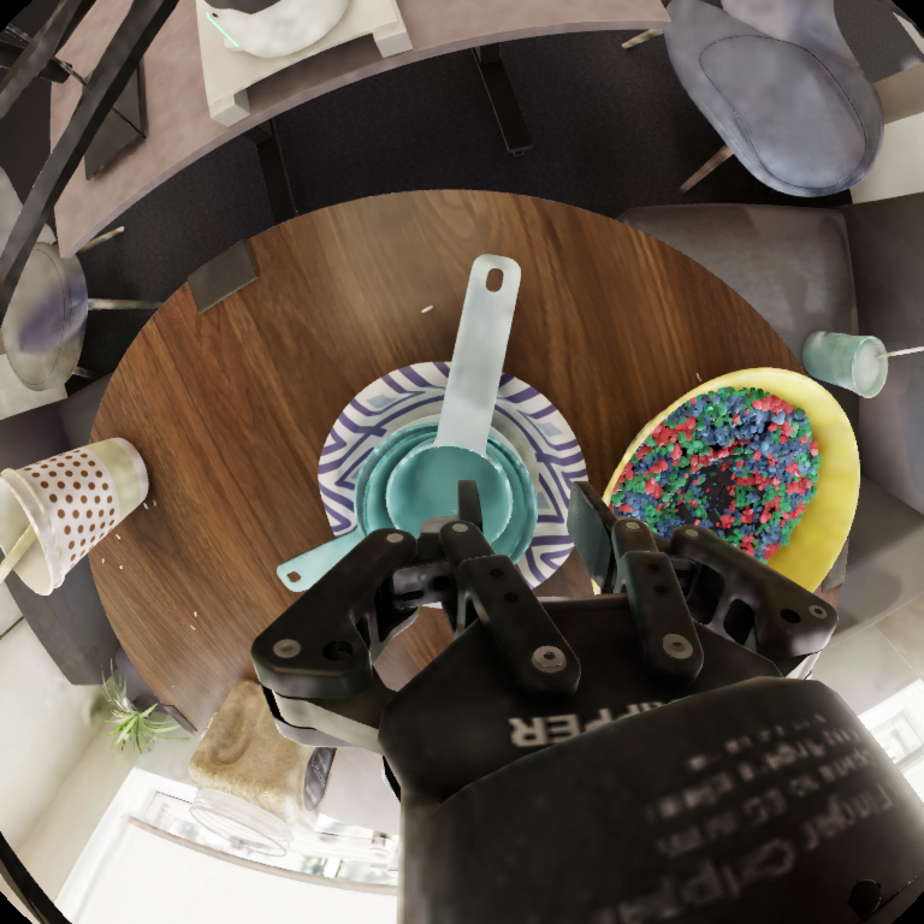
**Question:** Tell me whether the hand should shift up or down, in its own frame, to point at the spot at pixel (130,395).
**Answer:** up

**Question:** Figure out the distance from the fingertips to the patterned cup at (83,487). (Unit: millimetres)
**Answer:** 278

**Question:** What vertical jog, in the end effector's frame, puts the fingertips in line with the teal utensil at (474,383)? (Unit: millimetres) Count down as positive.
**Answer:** -43

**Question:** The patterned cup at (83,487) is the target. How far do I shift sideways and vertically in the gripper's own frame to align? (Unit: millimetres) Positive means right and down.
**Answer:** -274, 14

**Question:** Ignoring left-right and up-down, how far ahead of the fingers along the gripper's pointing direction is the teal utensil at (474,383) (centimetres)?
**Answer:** 3.1

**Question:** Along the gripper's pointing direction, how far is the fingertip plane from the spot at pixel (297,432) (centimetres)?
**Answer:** 10.5

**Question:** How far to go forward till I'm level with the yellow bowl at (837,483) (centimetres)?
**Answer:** 1.6

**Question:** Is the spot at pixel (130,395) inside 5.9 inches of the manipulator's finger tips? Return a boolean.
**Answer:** False

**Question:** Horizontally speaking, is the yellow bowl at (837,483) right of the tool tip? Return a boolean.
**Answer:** True

